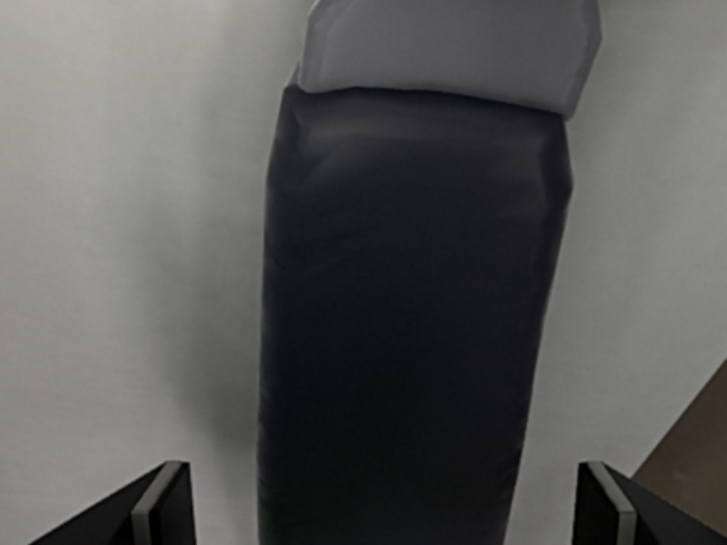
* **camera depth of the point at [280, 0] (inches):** 3
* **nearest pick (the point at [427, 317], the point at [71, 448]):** point at [427, 317]
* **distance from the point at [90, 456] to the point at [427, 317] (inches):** 5
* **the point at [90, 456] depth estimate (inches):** 6
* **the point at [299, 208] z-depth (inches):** 3
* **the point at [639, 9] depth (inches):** 3
